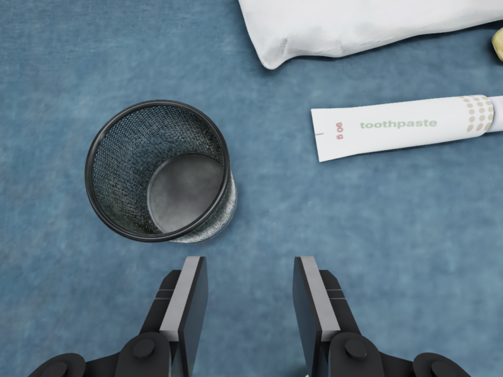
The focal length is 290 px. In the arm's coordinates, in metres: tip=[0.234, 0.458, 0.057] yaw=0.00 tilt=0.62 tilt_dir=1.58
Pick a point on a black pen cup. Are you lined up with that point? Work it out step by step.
Black pen cup: at (188, 211)
Going straight down, the gripper lands at: (251, 269)
Gap right in the image ≈ -0.057 m
Gap up in the image ≈ 0.051 m
Image right, in the arm's axes = (cos(yaw), sin(yaw)) = (cos(0.00), sin(0.00)) = (1.000, 0.000)
Image up, in the arm's axes = (-sin(yaw), cos(yaw)) = (0.000, 1.000)
Move = gap right × image right + gap up × image up = -0.057 × (1.000, 0.000) + 0.051 × (0.000, 1.000) = (-0.057, 0.051) m
Goal = tip + move = (0.234, 0.458) + (-0.057, 0.051) = (0.177, 0.509) m
Distance to move = √((-0.057)² + 0.051²) = 0.076 m
Lined up (within 0.02 m)? 0.076 ≥ 0.02, so no
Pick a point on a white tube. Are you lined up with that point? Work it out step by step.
White tube: at (474, 119)
Going straight down, the gripper lands at: (251, 269)
Gap right in the image ≈ 0.192 m
Gap up in the image ≈ 0.126 m
Image right, in the arm's axes = (cos(yaw), sin(yaw)) = (cos(0.00), sin(0.00)) = (1.000, 0.000)
Image up, in the arm's axes = (-sin(yaw), cos(yaw)) = (0.000, 1.000)
Move = gap right × image right + gap up × image up = 0.192 × (1.000, 0.000) + 0.126 × (0.000, 1.000) = (0.192, 0.126) m
Goal = tip + move = (0.234, 0.458) + (0.192, 0.126) = (0.426, 0.584) m
Distance to move = √(0.192² + 0.126²) = 0.230 m
Lined up (within 0.02 m)? 0.230 ≥ 0.02, so no
